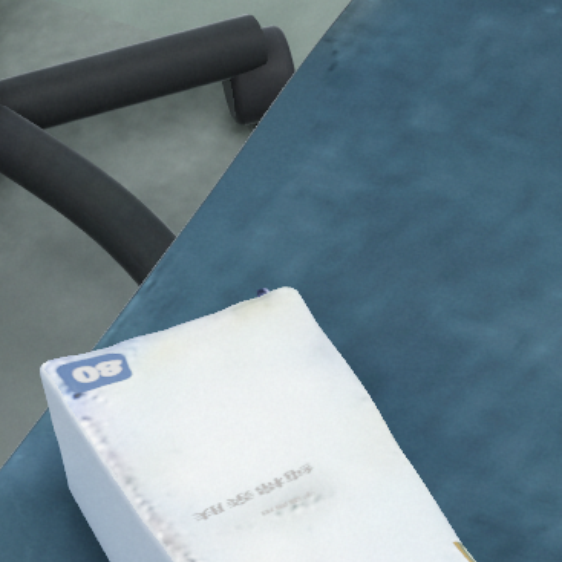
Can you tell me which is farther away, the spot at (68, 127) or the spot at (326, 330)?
spot at (68, 127)
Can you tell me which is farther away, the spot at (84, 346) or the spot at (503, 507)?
spot at (84, 346)
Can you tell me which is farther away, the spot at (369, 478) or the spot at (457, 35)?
spot at (457, 35)
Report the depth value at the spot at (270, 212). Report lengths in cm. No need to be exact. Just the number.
145
